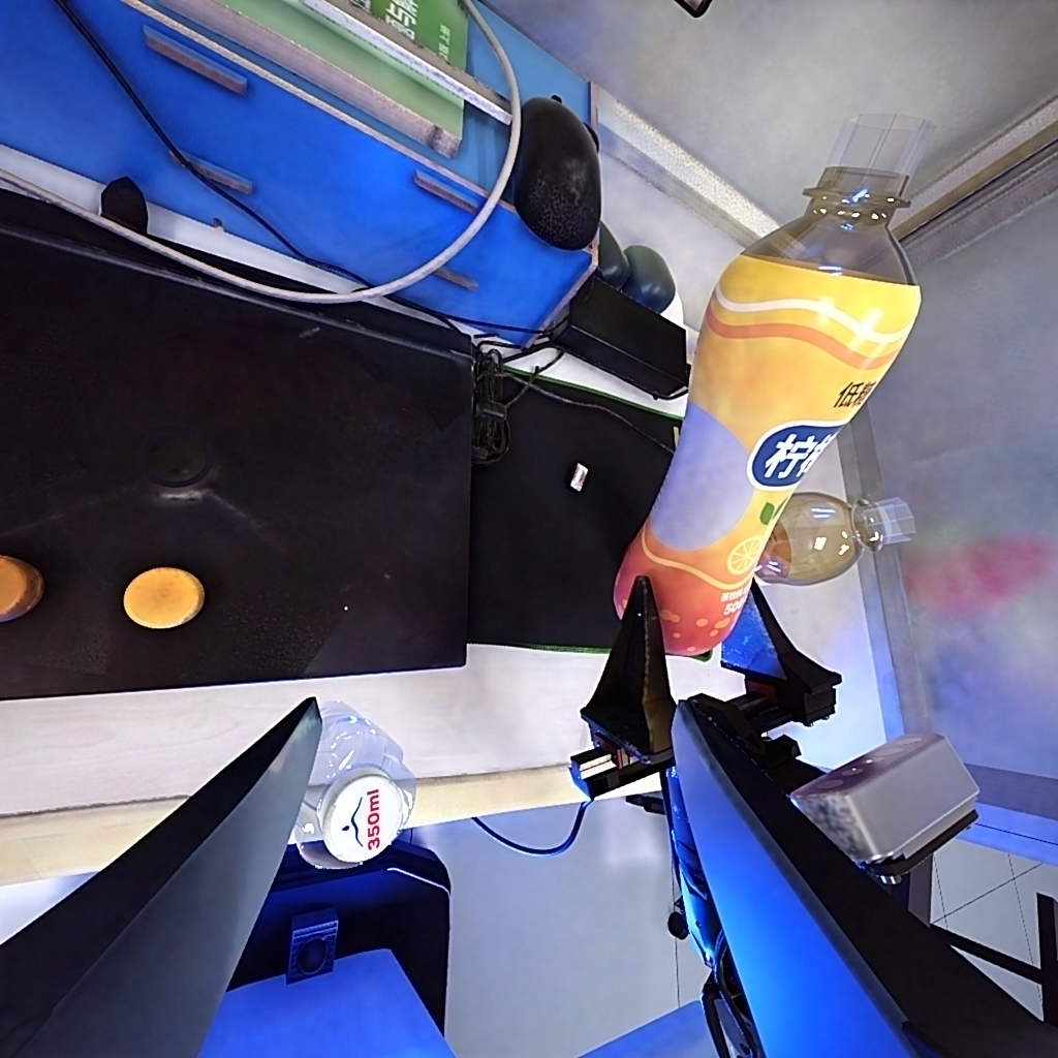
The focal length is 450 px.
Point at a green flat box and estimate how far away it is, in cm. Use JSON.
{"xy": [332, 45], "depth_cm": 24.5}
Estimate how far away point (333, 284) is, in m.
0.35
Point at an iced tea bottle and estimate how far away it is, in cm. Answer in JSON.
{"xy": [820, 274], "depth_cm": 14.0}
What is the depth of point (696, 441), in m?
0.19
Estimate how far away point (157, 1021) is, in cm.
6.2
